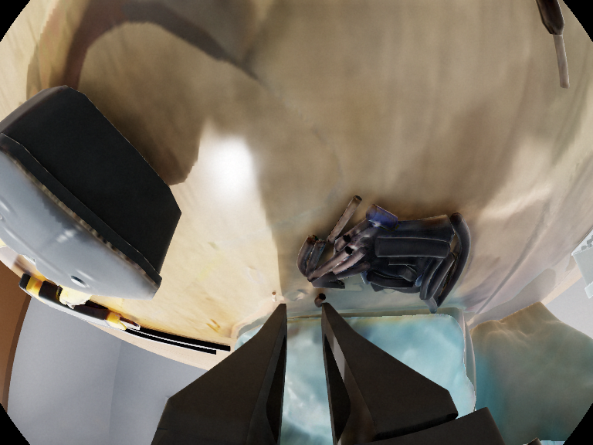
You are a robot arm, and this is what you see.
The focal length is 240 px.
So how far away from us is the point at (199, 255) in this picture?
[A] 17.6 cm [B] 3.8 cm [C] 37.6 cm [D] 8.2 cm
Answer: [D] 8.2 cm
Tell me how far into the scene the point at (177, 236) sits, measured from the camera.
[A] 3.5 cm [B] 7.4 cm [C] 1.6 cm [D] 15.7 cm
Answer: [B] 7.4 cm
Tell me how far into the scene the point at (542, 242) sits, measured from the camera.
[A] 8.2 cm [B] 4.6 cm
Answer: [A] 8.2 cm
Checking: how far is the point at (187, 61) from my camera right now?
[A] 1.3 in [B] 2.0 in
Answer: [A] 1.3 in
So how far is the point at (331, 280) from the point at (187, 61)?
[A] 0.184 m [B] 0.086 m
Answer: [B] 0.086 m
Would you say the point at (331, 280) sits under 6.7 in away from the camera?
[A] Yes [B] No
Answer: [A] Yes
